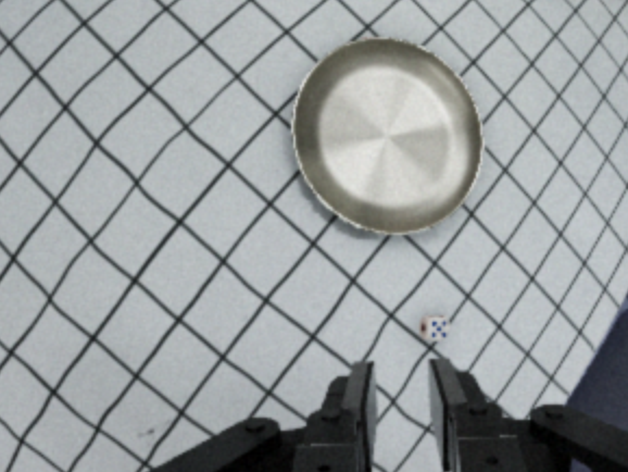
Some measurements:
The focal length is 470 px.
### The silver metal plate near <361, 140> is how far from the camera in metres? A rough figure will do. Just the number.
0.31

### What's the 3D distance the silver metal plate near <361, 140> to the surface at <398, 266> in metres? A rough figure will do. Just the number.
0.09

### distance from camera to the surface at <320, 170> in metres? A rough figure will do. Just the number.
0.30

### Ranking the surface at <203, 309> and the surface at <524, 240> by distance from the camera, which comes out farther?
surface at <524, 240>

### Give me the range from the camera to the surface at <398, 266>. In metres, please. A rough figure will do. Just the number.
0.31

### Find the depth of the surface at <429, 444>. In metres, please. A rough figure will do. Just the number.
0.31

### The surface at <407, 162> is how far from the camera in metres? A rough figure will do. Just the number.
0.31

